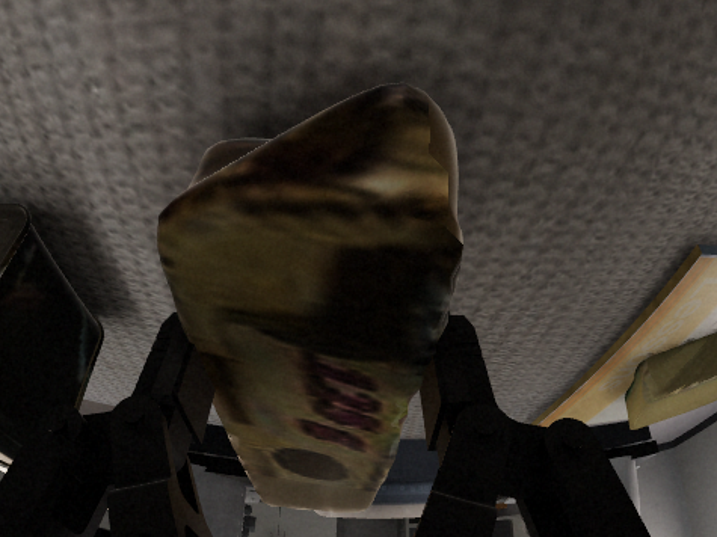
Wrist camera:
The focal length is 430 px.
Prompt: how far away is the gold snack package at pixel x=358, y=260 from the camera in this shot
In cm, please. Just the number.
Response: 8.1

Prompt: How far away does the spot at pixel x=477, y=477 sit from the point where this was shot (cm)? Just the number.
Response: 7.4

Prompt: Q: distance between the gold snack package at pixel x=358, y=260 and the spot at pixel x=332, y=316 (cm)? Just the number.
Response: 1.7

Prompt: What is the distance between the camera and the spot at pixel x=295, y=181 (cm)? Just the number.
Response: 7.3

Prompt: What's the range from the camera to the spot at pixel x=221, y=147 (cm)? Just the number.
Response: 10.0

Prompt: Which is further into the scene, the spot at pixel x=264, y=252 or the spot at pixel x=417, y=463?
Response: spot at pixel x=417, y=463

